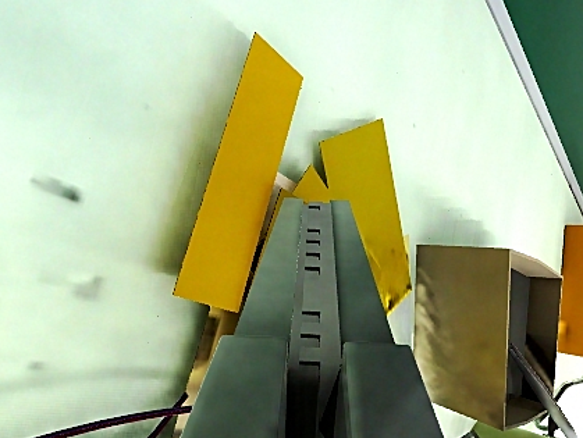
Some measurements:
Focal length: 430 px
Relative to the camera, point x=475, y=298 sits at a depth of 9 inches.
For point x=483, y=88 versus point x=187, y=206, closer to the camera is point x=187, y=206.
From the camera's viewpoint, the closer of point x=61, y=220 and point x=512, y=109 is point x=61, y=220.
The vector from point x=512, y=109 to point x=71, y=159 has a length of 15 inches.
